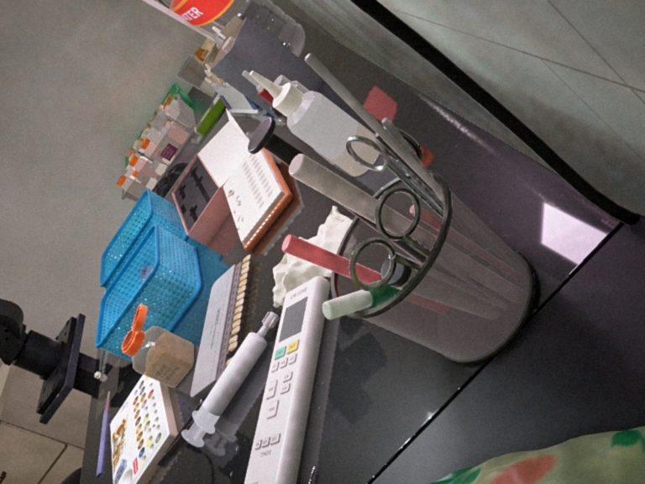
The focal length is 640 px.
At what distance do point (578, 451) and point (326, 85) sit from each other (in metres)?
0.577

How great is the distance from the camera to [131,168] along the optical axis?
66.19 inches

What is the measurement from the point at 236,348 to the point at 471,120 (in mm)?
729

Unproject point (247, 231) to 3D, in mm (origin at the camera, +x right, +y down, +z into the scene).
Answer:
(-79, -11, 671)

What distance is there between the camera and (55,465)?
75.00 inches

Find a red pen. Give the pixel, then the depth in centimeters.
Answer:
[330, 261], 34.2 centimeters

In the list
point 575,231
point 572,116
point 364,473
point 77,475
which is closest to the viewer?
point 575,231

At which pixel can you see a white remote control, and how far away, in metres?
[289,383], 0.451 metres

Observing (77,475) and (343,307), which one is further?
(77,475)

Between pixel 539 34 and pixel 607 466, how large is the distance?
22.7 cm

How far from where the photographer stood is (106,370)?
0.884m

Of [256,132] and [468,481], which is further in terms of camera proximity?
[256,132]

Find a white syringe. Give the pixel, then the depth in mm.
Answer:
(222, 397), 531 mm

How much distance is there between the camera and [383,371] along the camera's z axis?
400mm

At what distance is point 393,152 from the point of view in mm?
308

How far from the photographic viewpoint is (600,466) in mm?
242

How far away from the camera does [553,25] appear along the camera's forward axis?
0.318 m

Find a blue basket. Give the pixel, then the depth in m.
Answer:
[170, 244], 0.789 m

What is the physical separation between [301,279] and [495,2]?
269mm

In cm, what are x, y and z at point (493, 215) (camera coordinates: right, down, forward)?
(10.5, -1.6, 39.2)

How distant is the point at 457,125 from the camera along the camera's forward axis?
0.478 meters
